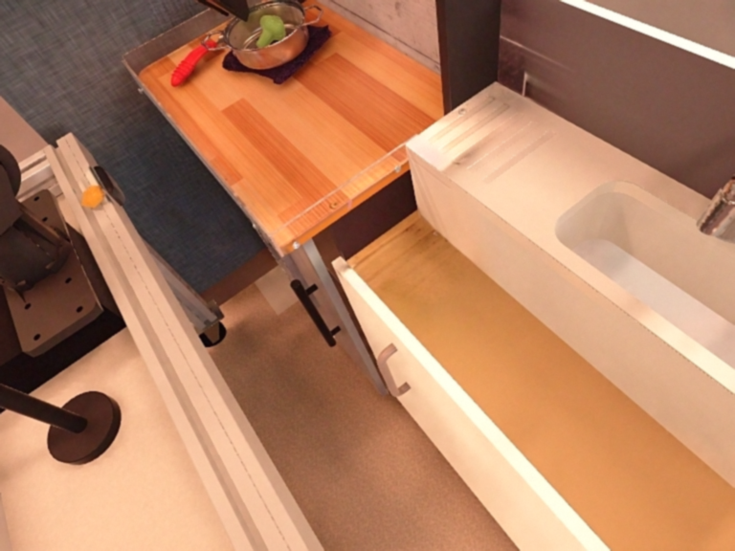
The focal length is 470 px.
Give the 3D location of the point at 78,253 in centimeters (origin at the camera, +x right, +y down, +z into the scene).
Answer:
(-28.8, -2.2, 46.9)

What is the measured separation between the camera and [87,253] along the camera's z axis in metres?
0.496

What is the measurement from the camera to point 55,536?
0.365 m

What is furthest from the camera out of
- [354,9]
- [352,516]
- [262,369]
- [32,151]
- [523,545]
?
[32,151]

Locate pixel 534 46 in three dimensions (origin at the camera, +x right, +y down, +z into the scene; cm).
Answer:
(13.5, -18.5, 37.9)

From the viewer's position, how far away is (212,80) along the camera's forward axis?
1.867ft

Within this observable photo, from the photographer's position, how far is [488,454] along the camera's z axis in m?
0.407

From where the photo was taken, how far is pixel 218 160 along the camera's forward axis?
0.488 metres

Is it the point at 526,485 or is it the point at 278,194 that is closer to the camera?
the point at 526,485

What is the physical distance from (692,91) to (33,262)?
530mm

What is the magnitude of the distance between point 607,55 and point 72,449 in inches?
20.15

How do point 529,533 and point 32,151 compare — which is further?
point 32,151

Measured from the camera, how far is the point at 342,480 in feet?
2.588

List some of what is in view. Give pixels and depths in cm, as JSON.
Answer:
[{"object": "black handle", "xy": [306, 285], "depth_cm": 66.4}, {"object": "purple cloth", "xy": [284, 70], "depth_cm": 53.3}, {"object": "white panel", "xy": [510, 493], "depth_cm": 43.3}, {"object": "green vegetable", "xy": [270, 30], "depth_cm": 54.3}, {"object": "spoon", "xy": [179, 74], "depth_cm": 57.0}]

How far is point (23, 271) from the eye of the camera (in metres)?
0.421

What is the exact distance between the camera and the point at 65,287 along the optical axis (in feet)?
1.398

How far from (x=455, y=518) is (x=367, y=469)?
0.159m

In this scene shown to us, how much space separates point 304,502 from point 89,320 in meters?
0.521
